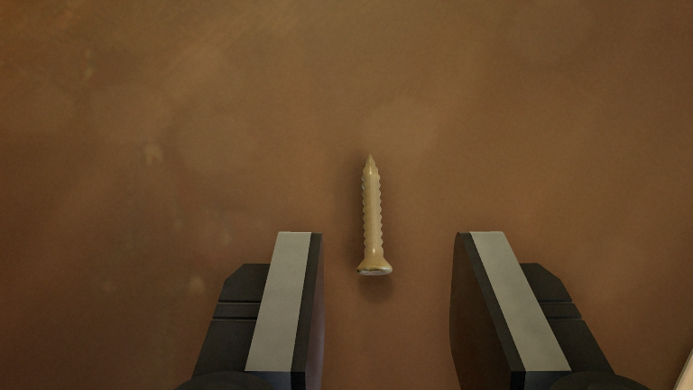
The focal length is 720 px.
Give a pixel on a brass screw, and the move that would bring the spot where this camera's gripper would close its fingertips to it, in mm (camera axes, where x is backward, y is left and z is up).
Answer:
(375, 256), offset (-32, 1, 5)

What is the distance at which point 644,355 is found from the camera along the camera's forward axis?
0.14 meters

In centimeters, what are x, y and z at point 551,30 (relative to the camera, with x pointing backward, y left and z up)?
(-15.7, -4.5, 3.6)

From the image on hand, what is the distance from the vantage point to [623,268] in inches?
5.80

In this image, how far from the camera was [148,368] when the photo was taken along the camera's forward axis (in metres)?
0.14

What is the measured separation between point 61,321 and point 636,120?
126 mm

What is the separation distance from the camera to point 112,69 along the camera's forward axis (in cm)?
15.6

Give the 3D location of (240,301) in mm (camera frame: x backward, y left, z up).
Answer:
(-99, 15, -15)

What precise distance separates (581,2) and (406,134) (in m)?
0.05

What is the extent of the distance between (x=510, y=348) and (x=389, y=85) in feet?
0.28

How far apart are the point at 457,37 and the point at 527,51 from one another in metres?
0.01

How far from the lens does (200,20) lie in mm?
158

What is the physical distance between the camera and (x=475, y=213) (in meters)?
0.15

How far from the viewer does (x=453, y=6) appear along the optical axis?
158 millimetres

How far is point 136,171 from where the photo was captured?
15.1 cm
